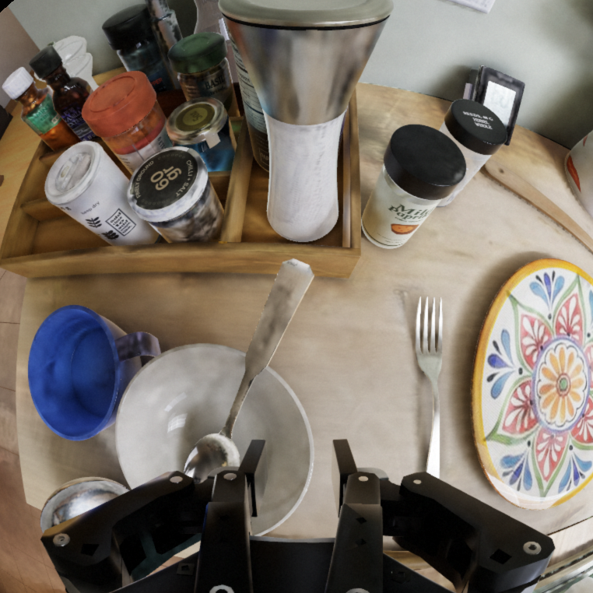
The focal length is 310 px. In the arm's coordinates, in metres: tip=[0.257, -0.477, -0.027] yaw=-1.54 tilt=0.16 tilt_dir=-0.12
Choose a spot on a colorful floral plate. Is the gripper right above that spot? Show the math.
Colorful floral plate: at (563, 399)
Going straight down, the gripper lands at: (299, 434)
Gap right in the picture: about 0.279 m
Gap up in the picture: about 0.003 m
Picture right, in the arm's axes = (cos(yaw), sin(yaw)) = (cos(-1.54), sin(-1.54)) = (0.031, -1.000)
Picture up, in the arm's axes = (-sin(yaw), cos(yaw)) = (1.000, 0.031)
Move = gap right * picture right + gap up * picture up = 0.279 * (0.031, -1.000) + 0.003 * (1.000, 0.031) = (0.012, -0.279) m
Target = tip + move = (0.257, -0.477) + (0.012, -0.279) = (0.269, -0.756) m
Distance to move = sqrt(0.012^2 + (-0.279)^2) = 0.279 m
Lined up (within 0.02 m)? 0.279 >= 0.02, so no
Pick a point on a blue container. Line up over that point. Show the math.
Blue container: at (68, 387)
Going straight down, the gripper lands at: (299, 434)
Gap right in the picture: about -0.222 m
Gap up in the picture: about 0.021 m
Picture right, in the arm's axes = (cos(yaw), sin(yaw)) = (cos(-1.54), sin(-1.54)) = (0.031, -1.000)
Picture up, in the arm's axes = (-sin(yaw), cos(yaw)) = (1.000, 0.031)
Move = gap right * picture right + gap up * picture up = -0.222 * (0.031, -1.000) + 0.021 * (1.000, 0.031) = (0.014, 0.223) m
Target = tip + move = (0.257, -0.477) + (0.014, 0.223) = (0.271, -0.254) m
Distance to move = sqrt(0.014^2 + 0.223^2) = 0.223 m
Lined up already (within 0.02 m)? 0.223 >= 0.02, so no
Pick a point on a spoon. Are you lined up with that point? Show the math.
Spoon: at (215, 445)
Going straight down, the gripper lands at: (299, 434)
Gap right in the picture: about -0.060 m
Gap up in the picture: about -0.012 m
Picture right, in the arm's axes = (cos(yaw), sin(yaw)) = (cos(-1.54), sin(-1.54)) = (0.031, -1.000)
Picture up, in the arm's axes = (-sin(yaw), cos(yaw)) = (1.000, 0.031)
Move = gap right * picture right + gap up * picture up = -0.060 * (0.031, -1.000) + (-0.012) * (1.000, 0.031) = (-0.014, 0.060) m
Target = tip + move = (0.257, -0.477) + (-0.014, 0.060) = (0.243, -0.417) m
Distance to move = sqrt((-0.014)^2 + 0.060^2) = 0.062 m
Lined up (within 0.02 m)? 0.062 >= 0.02, so no
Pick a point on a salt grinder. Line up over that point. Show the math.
Salt grinder: at (310, 159)
Going straight down, the gripper lands at: (299, 434)
Gap right in the picture: about 0.006 m
Gap up in the picture: about 0.158 m
Picture right, in the arm's axes = (cos(yaw), sin(yaw)) = (cos(-1.54), sin(-1.54)) = (0.031, -1.000)
Picture up, in the arm's axes = (-sin(yaw), cos(yaw)) = (1.000, 0.031)
Move = gap right * picture right + gap up * picture up = 0.006 * (0.031, -1.000) + 0.158 * (1.000, 0.031) = (0.158, -0.001) m
Target = tip + move = (0.257, -0.477) + (0.158, -0.001) = (0.415, -0.478) m
Distance to move = sqrt(0.158^2 + (-0.001)^2) = 0.158 m
Lined up already (within 0.02 m)? 0.158 >= 0.02, so no
